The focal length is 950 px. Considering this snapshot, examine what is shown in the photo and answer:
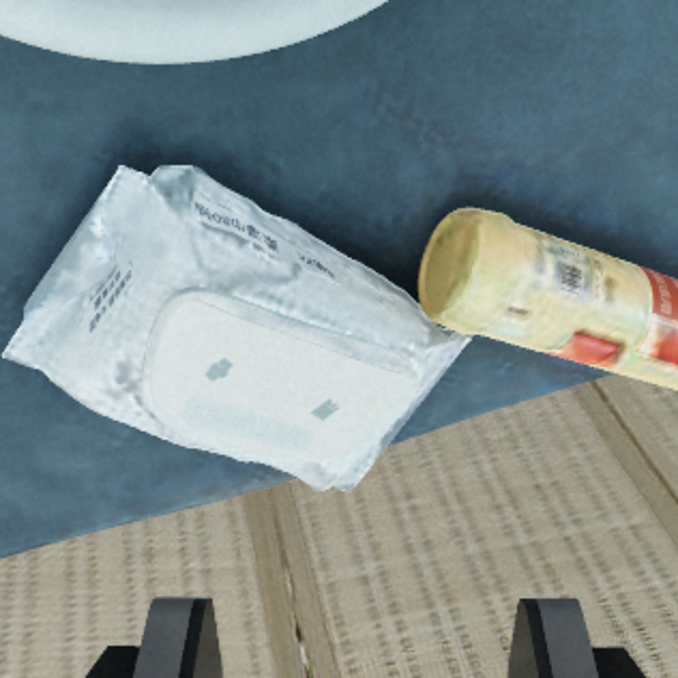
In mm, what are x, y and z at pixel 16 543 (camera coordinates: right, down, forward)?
(-178, 113, 533)

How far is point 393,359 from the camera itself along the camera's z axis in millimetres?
424

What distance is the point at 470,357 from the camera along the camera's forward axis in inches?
20.53

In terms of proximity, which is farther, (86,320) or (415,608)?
(415,608)

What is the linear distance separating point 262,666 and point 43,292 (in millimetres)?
714

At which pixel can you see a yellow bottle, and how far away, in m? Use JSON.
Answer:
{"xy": [584, 297], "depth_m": 0.442}

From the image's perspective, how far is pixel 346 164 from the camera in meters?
0.437

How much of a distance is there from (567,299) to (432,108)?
0.353ft

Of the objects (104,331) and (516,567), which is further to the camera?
(516,567)

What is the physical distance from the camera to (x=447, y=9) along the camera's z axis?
0.403 metres

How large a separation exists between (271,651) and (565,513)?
408 millimetres

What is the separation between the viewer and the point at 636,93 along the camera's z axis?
446 mm

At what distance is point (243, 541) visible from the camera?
3.807ft

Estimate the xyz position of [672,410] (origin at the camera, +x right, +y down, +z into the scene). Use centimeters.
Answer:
(47.4, 10.2, 134.7)

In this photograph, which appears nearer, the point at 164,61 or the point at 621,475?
the point at 164,61

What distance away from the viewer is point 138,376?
15.90 inches

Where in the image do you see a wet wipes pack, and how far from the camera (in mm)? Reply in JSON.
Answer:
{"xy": [217, 329], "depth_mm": 389}

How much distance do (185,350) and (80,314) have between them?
0.181ft

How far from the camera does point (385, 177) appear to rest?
44.5cm
